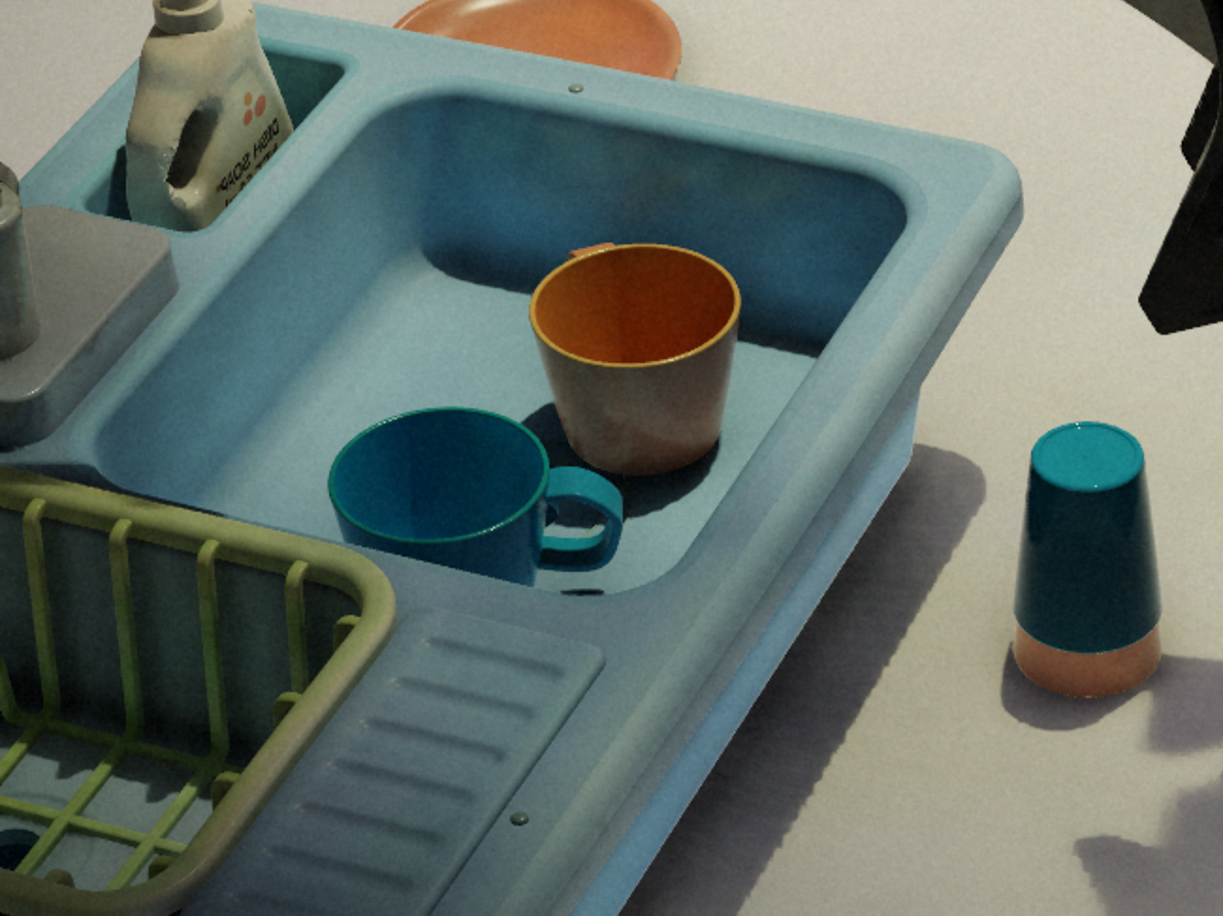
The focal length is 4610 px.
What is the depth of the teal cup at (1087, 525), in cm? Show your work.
Real size ≈ 6.3 cm
Edge pixels: (1087, 421), (1087, 654)
Size in pixels = 654 - 421 = 233 px
Depth = focal length × real size / size in pixels = 4610 × 6.3 / 233 = 124.6 cm
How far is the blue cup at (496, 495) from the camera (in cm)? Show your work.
Real size ≈ 7.8 cm
Edge pixels: (335, 457), (622, 526)
Size in pixels = √((622 - 335)² + (526 - 457)²) = 295 px
Depth = focal length × real size / size in pixels = 4610 × 7.8 / 295 = 121.9 cm
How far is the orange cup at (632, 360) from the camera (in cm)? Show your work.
Real size ≈ 6.6 cm
Edge pixels: (629, 473), (637, 244)
Size in pixels = √((637 - 629)² + (473 - 244)²) = 229 px
Depth = focal length × real size / size in pixels = 4610 × 6.6 / 229 = 132.9 cm
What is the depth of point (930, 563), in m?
1.301
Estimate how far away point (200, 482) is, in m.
1.262
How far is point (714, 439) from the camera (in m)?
1.282
